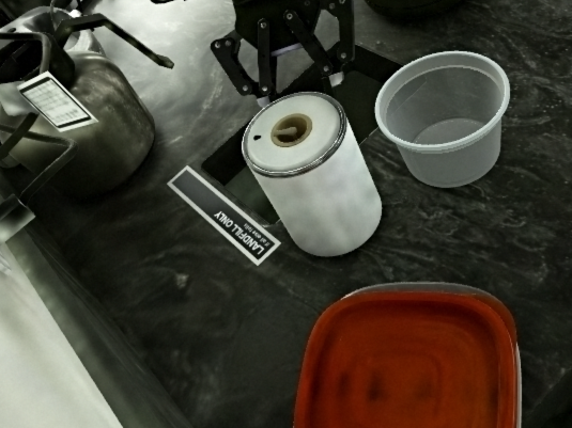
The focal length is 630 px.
1. Quick check: width of the translucent plastic tub at 427,126? [millimeters]
113
2. Which is the closer of the two, the square tub at 398,287 or the translucent plastic tub at 427,126?
square tub
